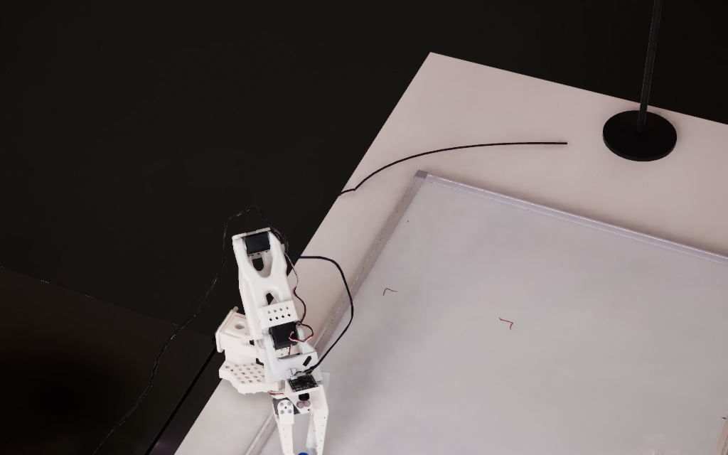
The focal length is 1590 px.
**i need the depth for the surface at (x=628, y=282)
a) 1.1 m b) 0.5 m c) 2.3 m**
c

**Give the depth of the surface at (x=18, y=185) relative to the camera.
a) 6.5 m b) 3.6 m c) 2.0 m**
b

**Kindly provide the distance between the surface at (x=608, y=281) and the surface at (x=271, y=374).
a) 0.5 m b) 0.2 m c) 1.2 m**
a

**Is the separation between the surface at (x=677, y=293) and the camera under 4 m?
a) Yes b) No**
a

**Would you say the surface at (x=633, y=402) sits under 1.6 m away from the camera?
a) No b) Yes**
a

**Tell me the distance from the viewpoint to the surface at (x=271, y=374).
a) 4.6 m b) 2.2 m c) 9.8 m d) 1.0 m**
b

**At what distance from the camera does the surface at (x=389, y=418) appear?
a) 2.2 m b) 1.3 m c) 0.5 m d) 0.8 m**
a

